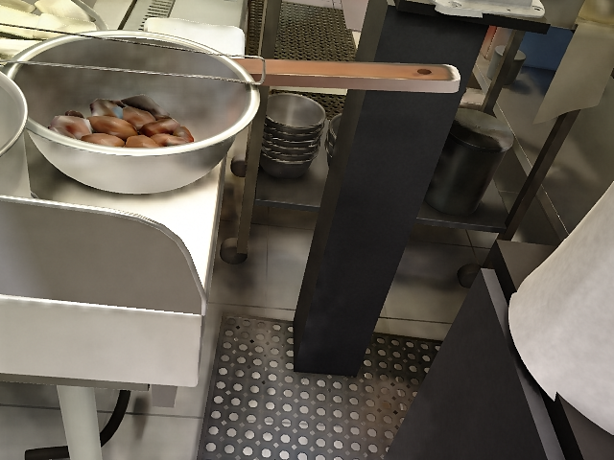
Q: Which lies at the greater depth: the surface at (366, 227) or the strainer at (378, 73)?
A: surface at (366, 227)
Q: How far from the strainer at (378, 73) is the surface at (303, 372) in meters? Leave out the unit.
A: 0.881
Q: Could you figure out which of the surface at (447, 190) and the surface at (243, 114) is farther away?
A: surface at (447, 190)
Q: I'm checking: the surface at (303, 372) further than 2 meters from the camera? Reply YES or NO.
A: NO.
Q: What depth would a depth sensor at the camera report for the surface at (377, 246) in meters? Leave out the unit.
A: 1.040
Q: Which is nearest the camera out of the surface at (602, 197) and the surface at (271, 376)?
A: surface at (602, 197)
Q: I want to know how far the surface at (243, 114) is from the surface at (377, 246). Answer in meters. Leave out the unit.
A: 0.655
